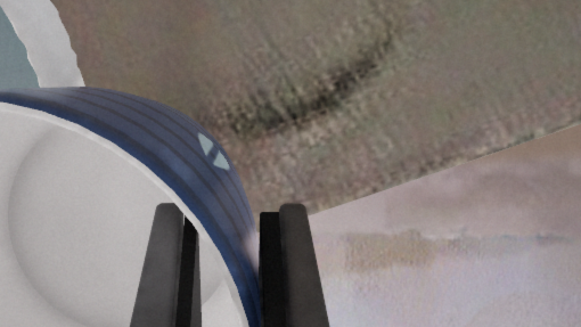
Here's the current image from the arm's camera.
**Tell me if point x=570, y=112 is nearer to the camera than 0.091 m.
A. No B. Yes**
A

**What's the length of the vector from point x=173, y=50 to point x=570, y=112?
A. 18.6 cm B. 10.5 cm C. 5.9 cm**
B

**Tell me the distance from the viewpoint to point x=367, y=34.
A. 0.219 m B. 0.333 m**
A

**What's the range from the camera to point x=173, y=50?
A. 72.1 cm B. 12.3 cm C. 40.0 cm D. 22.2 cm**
D

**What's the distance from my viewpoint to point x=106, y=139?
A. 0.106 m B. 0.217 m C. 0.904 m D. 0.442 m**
A

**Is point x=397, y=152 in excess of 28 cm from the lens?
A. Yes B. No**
B

